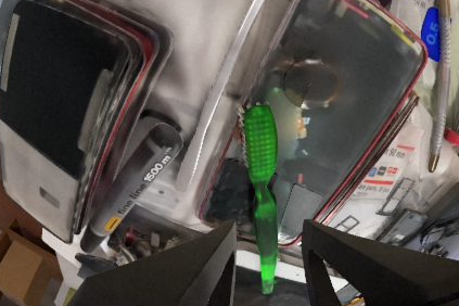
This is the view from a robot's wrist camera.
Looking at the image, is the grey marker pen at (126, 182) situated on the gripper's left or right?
Left.
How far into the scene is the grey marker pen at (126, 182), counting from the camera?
11.9cm.
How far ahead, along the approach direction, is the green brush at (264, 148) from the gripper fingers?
2.3cm.
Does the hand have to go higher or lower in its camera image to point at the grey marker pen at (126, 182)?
Up.
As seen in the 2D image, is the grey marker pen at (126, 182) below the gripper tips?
No.
